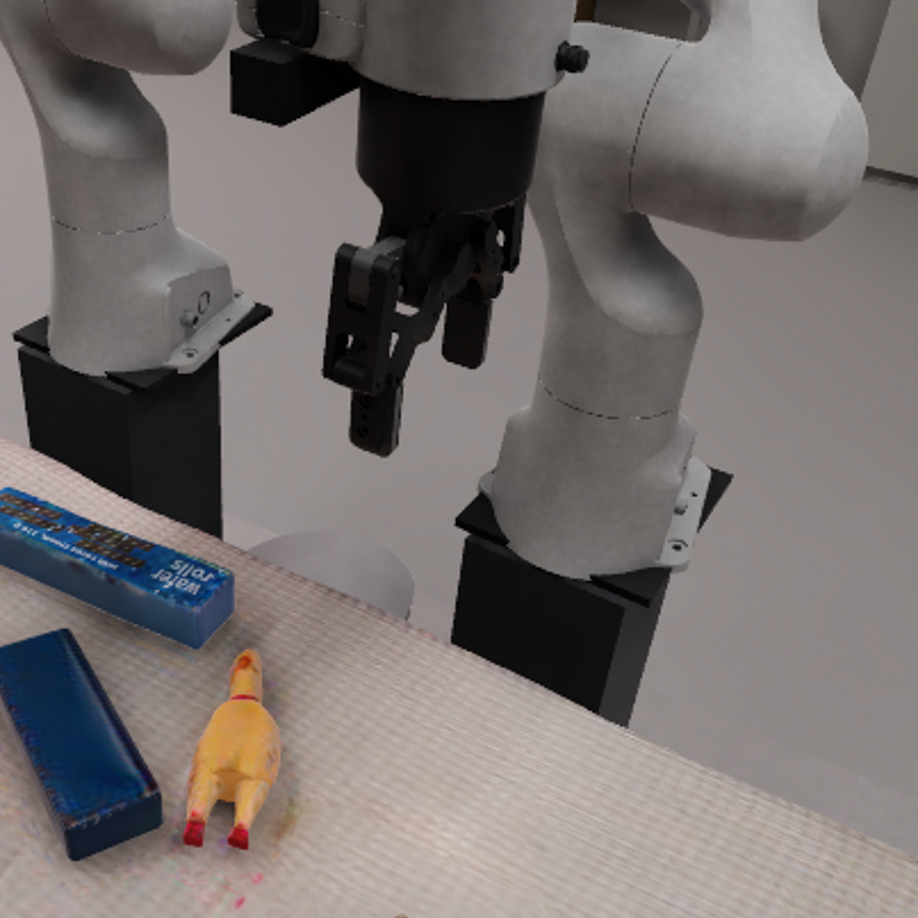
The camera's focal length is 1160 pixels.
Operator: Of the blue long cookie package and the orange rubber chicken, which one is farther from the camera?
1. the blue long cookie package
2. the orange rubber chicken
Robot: 1
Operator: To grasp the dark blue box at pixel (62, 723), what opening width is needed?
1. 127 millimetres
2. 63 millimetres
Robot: 2
